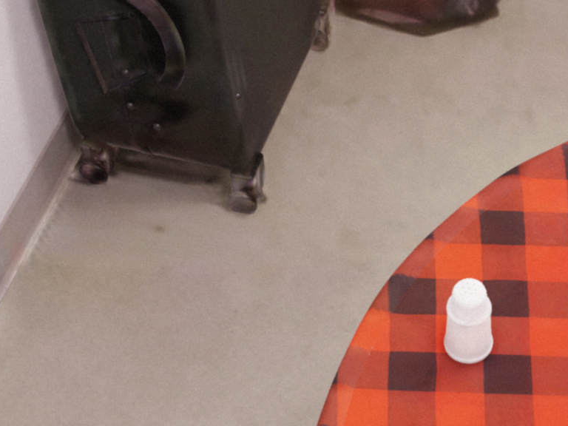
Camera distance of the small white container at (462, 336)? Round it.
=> 1.3 meters from the camera.
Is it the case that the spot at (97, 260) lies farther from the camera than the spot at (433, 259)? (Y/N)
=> Y.
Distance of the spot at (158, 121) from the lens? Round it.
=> Approximately 2.4 meters.
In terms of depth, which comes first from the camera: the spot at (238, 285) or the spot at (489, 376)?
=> Looks like the spot at (489, 376).
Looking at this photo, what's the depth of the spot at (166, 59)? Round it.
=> Depth: 2.3 meters.
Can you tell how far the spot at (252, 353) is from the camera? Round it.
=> Around 2.3 meters.
